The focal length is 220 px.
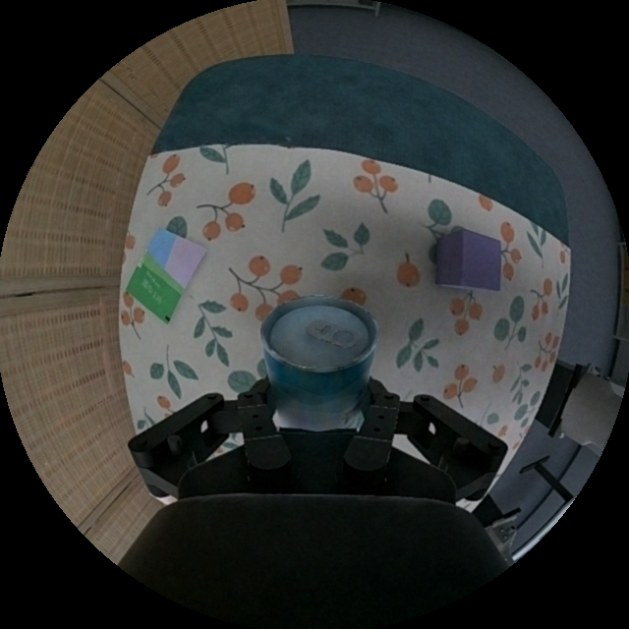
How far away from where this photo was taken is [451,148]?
18.6cm

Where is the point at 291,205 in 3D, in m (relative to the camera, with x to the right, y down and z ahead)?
(-0.024, -0.112, 0.207)

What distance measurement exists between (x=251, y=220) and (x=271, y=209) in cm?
2.4

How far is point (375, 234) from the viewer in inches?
8.17

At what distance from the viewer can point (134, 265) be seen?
222 mm

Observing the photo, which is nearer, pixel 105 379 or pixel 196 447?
pixel 196 447

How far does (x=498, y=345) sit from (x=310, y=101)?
1.305 ft

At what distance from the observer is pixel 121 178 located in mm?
310

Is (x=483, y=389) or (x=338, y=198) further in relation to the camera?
(x=483, y=389)

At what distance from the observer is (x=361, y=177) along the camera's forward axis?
0.199 m

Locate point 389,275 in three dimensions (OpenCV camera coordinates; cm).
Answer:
(7.6, -3.9, 21.2)

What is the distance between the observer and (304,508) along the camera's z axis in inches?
0.73

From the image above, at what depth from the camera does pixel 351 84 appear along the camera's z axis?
0.178m

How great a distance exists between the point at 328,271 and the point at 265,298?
6.9 cm

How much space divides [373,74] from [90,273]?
2.049 feet

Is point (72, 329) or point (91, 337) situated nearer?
point (72, 329)

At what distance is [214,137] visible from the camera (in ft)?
0.645
